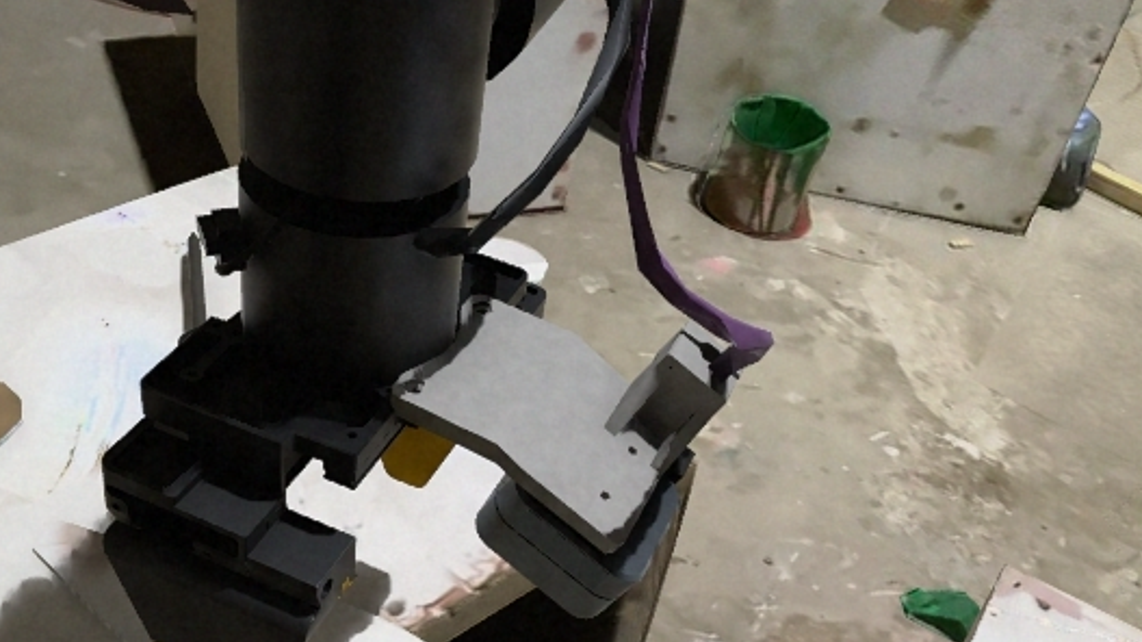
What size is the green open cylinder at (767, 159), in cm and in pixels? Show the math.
True size: about 15.0 cm
Edges: (738, 232), (791, 100)
Size in the image = sqrt((791 - 738)^2 + (232 - 100)^2) = 142 px
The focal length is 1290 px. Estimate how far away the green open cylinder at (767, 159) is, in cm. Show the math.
Depth = focal length * true size / size in the image = 1290 * 15.0 / 142 = 136.3 cm
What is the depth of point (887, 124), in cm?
130.9
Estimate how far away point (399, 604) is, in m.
0.48
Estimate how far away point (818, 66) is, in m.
1.28
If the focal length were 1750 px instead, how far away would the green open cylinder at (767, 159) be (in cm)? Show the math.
Depth = focal length * true size / size in the image = 1750 * 15.0 / 142 = 184.9 cm
